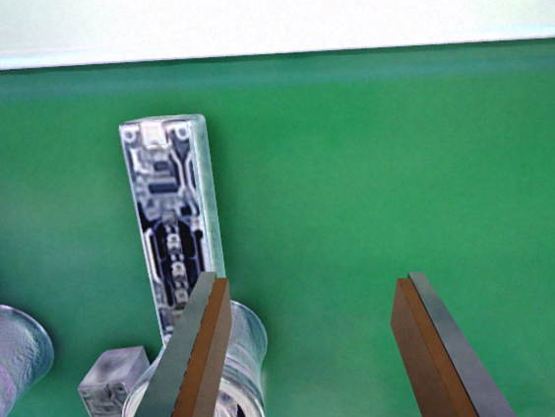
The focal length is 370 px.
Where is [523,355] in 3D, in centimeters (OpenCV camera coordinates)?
(14.3, 8.5, 20.7)

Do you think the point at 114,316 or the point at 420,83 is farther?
the point at 114,316

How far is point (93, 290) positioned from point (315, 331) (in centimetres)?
12.0

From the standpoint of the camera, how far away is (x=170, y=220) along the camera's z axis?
136mm

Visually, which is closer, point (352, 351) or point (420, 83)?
point (420, 83)

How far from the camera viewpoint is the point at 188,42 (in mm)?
132

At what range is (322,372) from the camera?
21.7cm

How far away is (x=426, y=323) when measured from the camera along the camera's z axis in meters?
0.073

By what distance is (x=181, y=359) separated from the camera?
0.218 ft

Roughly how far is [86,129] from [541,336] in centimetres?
25.6

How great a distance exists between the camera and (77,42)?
0.439 feet

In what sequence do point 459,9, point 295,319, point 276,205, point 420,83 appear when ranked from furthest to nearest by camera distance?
point 295,319 > point 276,205 > point 420,83 > point 459,9

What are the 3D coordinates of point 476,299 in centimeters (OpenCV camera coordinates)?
(10.6, 4.8, 19.1)

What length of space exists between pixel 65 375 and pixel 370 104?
230 millimetres

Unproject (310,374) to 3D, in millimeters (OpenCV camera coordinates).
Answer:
(20, 99, 218)

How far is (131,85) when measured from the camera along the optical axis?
0.490ft

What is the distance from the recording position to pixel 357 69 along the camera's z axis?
0.143 meters

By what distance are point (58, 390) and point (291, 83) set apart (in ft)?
0.754

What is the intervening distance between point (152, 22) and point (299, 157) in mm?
75

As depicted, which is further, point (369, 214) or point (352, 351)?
point (352, 351)

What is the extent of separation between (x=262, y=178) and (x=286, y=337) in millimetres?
96

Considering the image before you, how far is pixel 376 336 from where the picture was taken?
0.204m

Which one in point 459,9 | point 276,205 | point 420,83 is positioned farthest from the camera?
point 276,205
